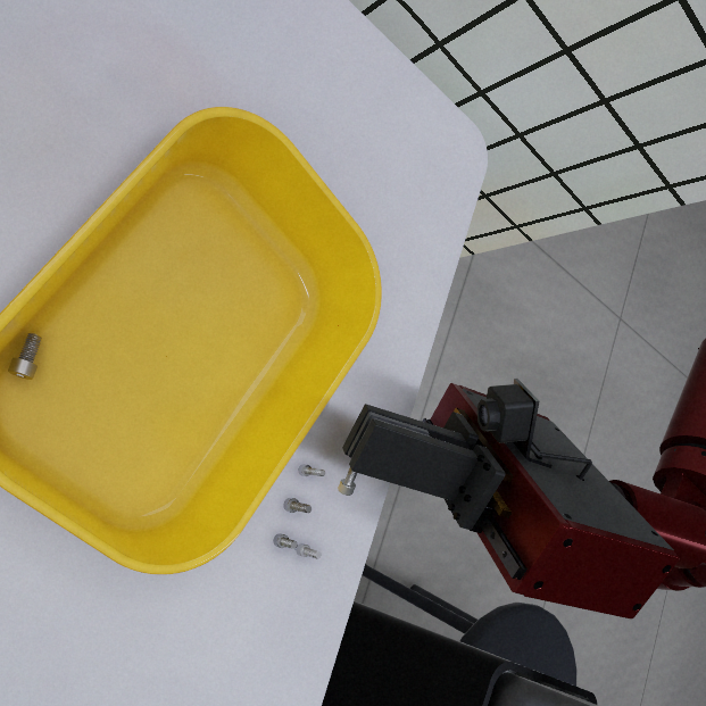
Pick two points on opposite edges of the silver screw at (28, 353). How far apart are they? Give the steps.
Actual size ≈ 2.5 cm
Edges: (19, 377), (36, 334)
Size in pixels = √((36 − 19)² + (377 − 334)²) = 46 px
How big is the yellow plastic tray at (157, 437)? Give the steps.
Actual size ≈ 24.9 cm
Edges: (38, 511), (334, 195)
Size in pixels = √((334 − 38)² + (511 − 195)²) = 433 px
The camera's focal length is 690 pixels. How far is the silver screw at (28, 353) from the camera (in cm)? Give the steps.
Distance = focal length × actual size / size in pixels = 690 × 2.5 / 46 = 37.5 cm
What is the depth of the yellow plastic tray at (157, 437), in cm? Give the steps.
Distance = focal length × actual size / size in pixels = 690 × 24.9 / 433 = 39.7 cm
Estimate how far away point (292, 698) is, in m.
0.497
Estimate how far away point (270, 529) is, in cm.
47.9
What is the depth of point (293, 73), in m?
0.476
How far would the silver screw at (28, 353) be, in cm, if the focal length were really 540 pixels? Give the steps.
Distance = focal length × actual size / size in pixels = 540 × 2.5 / 46 = 29.3 cm
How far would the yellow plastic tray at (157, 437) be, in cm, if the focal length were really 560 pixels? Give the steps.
Distance = focal length × actual size / size in pixels = 560 × 24.9 / 433 = 32.2 cm
